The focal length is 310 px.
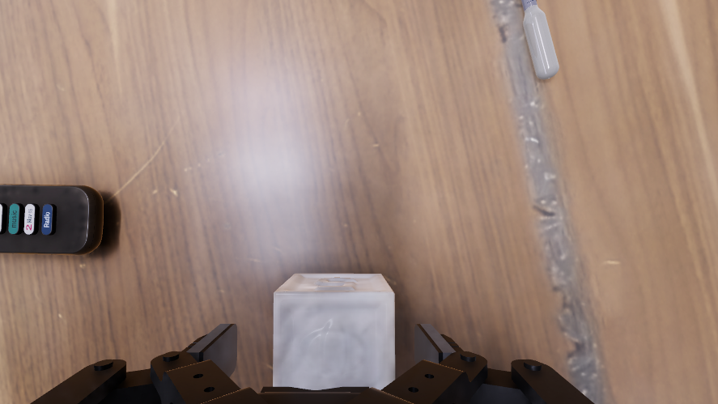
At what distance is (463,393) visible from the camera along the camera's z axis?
0.281 ft

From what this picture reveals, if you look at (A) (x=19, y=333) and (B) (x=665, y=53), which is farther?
(B) (x=665, y=53)

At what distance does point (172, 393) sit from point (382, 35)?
0.684 feet

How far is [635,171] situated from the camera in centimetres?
20.2

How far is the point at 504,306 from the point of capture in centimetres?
19.3

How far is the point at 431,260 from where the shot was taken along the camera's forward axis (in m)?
0.193

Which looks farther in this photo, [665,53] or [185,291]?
[665,53]

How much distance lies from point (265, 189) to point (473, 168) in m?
0.129

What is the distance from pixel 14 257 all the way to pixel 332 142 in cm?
21.3

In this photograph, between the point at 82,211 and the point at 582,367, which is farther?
the point at 582,367

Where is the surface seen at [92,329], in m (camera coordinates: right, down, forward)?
(-0.166, 0.079, 0.182)

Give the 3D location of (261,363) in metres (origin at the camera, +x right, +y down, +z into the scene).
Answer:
(-0.060, 0.099, 0.185)

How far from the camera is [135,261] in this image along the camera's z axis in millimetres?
187

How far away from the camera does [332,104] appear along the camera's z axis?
198 millimetres

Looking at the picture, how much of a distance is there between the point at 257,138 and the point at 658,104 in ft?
0.811

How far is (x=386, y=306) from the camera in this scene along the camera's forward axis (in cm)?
13.7

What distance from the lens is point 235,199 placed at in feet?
0.629

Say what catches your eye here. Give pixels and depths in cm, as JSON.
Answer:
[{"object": "pipette", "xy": [536, 32], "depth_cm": 19.5}]
